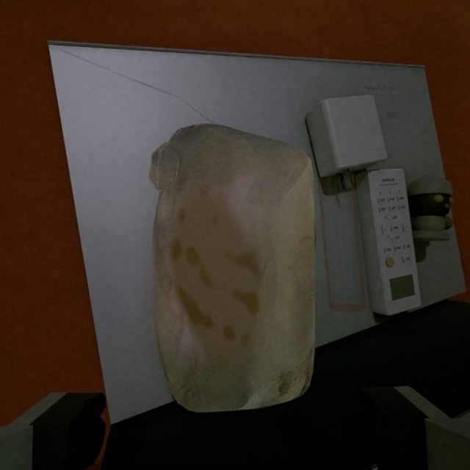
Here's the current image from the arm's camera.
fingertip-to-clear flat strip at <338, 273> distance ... 5.9 inches
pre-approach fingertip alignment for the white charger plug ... 3.2 inches to the right, 5.2 inches up
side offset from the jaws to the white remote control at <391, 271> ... 5.4 inches to the right
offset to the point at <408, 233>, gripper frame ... 6.2 inches to the right, 2.5 inches up, 6.1 inches forward
